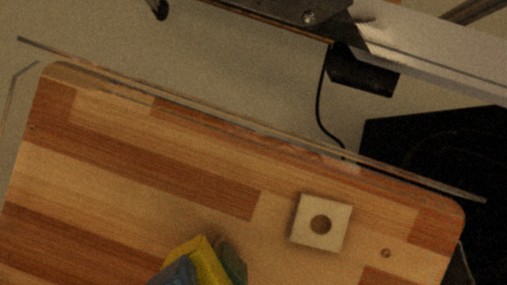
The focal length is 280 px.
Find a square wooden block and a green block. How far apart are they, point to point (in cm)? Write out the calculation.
Square wooden block: pixel (320, 240), depth: about 23.6 cm
Green block: pixel (239, 281), depth: about 19.6 cm
Offset in the image plane: about 7.3 cm
Depth offset = 23.6 - 19.6 = 4.0 cm
Straight-line distance = sqrt(offset in the image plane^2 + depth offset^2) = sqrt(7.3^2 + 4.0^2) = 8.3 cm
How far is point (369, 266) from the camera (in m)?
0.246
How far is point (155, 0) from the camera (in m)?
0.674
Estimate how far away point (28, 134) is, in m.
0.258
